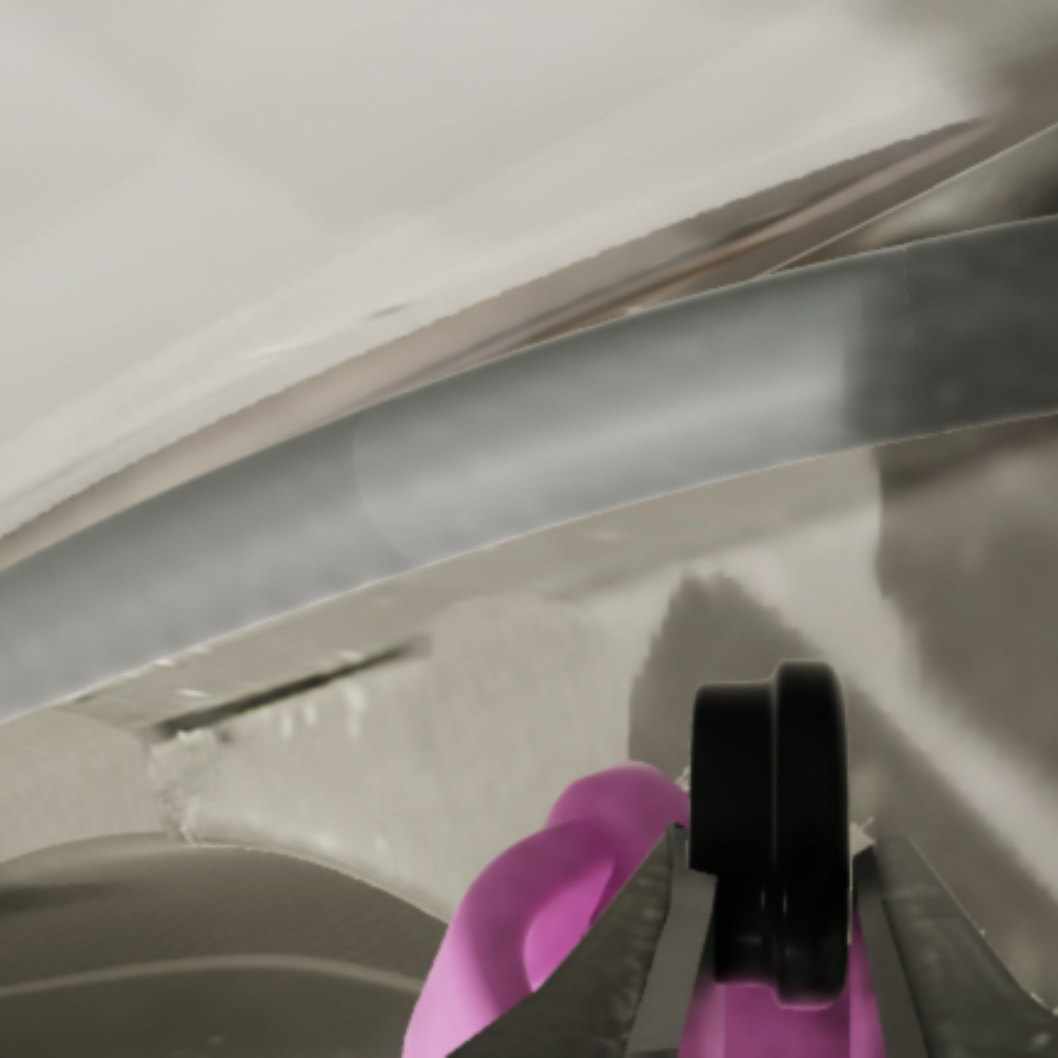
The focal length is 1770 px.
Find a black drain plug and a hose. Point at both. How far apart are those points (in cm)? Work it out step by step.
Black drain plug: at (772, 858), depth ≈ 12.6 cm
Hose: at (393, 493), depth ≈ 14.0 cm
Offset in the image plane ≈ 3.9 cm
Depth offset = 14.0 - 12.6 = 1.4 cm
Distance = √(offset in the image plane² + depth offset²) = √(3.9² + 1.4²) = 4.1 cm
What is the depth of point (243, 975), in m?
0.456
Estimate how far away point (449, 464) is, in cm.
13.8
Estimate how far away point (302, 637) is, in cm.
23.7
